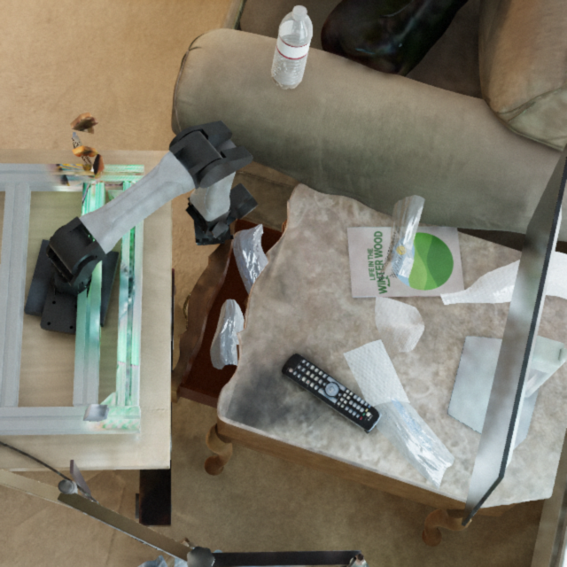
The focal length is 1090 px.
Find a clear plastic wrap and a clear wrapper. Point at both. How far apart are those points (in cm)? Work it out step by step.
Clear plastic wrap: at (370, 359), depth ≈ 210.5 cm
Clear wrapper: at (398, 262), depth ≈ 214.7 cm
Gap in the image plane ≈ 19.7 cm
Depth gap = 214.7 − 210.5 = 4.2 cm
Total distance = √(gap in the image plane² + depth gap²) = √(19.7² + 4.2²) = 20.1 cm
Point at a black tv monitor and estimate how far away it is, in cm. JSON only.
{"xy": [498, 404], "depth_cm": 183.2}
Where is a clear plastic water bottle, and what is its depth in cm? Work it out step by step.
Pixel: (298, 42)
Edge pixels: (275, 47), (307, 55)
Span in the image = √((307 − 275)² + (55 − 47)²) = 33 px
Real span ≈ 6.3 cm
Distance from the camera = focal length × real span ÷ span in the image = 1090 × 6.3 ÷ 33 = 208.1 cm
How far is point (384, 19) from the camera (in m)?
2.190
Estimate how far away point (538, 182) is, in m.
2.149
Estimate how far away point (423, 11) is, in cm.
224.4
